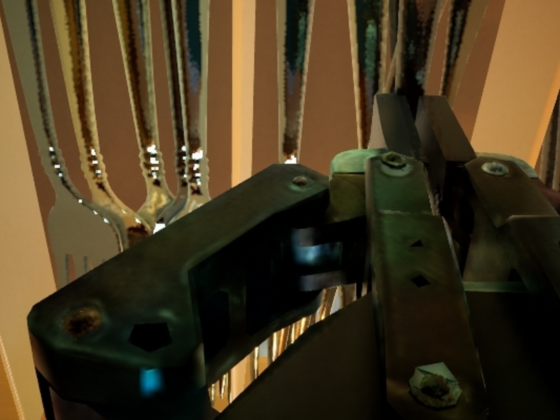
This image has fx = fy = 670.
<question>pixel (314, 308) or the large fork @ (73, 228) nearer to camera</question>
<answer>pixel (314, 308)</answer>
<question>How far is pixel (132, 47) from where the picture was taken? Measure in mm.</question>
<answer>178mm</answer>
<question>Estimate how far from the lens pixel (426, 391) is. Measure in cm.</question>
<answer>7.2cm</answer>
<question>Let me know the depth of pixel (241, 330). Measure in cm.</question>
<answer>11.3cm</answer>
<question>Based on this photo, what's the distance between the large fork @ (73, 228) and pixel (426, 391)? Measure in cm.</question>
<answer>17.3cm</answer>
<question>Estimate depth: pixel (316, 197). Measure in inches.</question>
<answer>4.5in</answer>
